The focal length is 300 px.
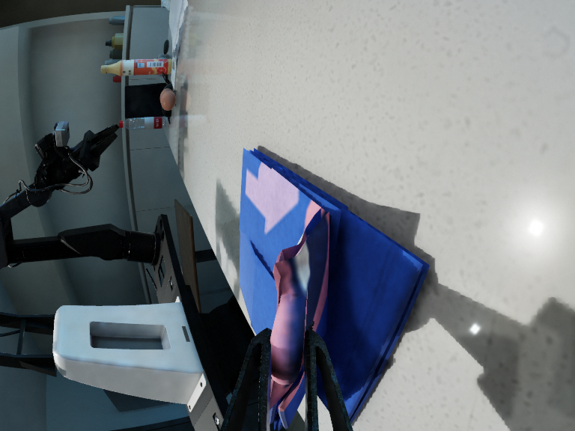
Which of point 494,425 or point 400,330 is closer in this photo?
point 494,425

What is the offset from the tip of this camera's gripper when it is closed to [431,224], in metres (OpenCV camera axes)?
(0.064, -0.050, 0.003)

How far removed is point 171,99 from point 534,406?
92.4 cm

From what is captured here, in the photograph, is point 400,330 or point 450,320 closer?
point 450,320

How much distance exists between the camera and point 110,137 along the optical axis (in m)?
0.53

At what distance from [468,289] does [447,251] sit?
1.9cm

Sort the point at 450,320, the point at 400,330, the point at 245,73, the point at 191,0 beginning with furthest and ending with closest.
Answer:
the point at 191,0
the point at 245,73
the point at 400,330
the point at 450,320

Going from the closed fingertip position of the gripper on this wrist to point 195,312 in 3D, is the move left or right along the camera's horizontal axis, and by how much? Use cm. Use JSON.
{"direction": "left", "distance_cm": 17.2}

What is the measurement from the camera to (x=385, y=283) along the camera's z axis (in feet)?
0.45

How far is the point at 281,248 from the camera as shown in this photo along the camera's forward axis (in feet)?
0.69

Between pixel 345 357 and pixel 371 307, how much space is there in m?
0.05

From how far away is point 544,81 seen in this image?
2.57 inches

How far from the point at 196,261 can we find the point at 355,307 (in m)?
1.41

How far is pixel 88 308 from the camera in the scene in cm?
38.9

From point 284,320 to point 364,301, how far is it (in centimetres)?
6.5

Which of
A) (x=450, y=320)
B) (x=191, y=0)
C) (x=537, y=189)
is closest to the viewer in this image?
(x=537, y=189)

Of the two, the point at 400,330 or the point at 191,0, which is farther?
the point at 191,0

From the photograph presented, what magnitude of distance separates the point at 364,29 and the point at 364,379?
0.670 ft

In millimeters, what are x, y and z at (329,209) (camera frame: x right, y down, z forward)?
(23, -3, 161)

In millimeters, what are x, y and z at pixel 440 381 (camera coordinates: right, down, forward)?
(77, 83, 118)

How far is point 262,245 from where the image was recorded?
24.7cm

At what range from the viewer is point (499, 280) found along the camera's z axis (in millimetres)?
92

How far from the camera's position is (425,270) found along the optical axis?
0.12 m

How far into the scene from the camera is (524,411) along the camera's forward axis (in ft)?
0.25

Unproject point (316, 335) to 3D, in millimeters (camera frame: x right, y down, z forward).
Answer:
(11, 48, 111)

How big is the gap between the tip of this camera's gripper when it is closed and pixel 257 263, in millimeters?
131

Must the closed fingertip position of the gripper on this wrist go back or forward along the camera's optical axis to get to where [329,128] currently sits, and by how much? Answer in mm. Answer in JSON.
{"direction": "forward", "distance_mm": 61}
